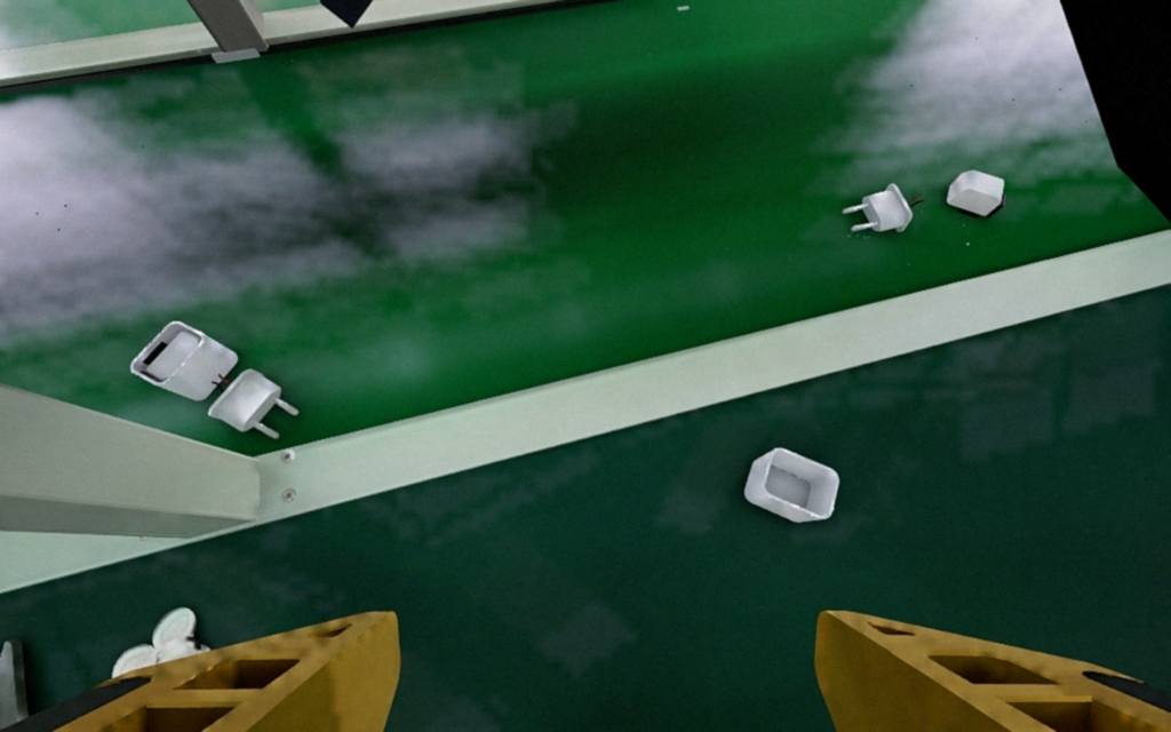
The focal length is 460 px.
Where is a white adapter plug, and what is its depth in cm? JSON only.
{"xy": [883, 205], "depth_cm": 35.6}
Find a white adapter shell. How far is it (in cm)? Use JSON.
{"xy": [801, 477], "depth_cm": 28.1}
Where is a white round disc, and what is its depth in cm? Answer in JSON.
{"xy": [178, 626], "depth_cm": 24.6}
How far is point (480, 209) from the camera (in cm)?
36.8
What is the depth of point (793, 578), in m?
0.262
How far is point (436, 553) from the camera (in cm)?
26.4
